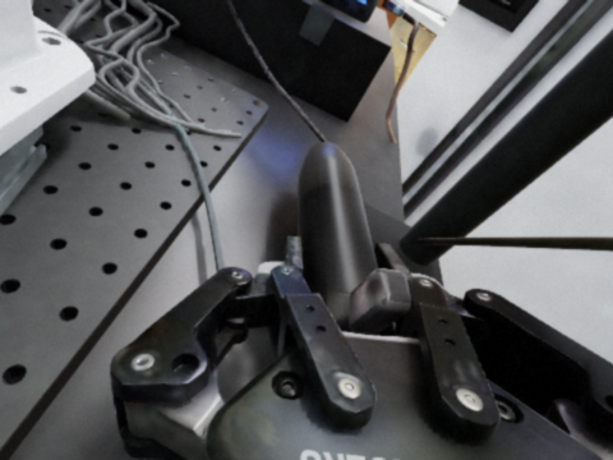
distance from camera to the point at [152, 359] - 7.2 centimeters
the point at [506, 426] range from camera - 7.5 centimeters
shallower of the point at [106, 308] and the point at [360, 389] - the point at [360, 389]
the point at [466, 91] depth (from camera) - 83.9 centimeters
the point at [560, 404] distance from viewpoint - 9.0 centimeters
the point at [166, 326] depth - 8.3 centimeters
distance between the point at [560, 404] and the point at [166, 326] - 10.5 centimeters
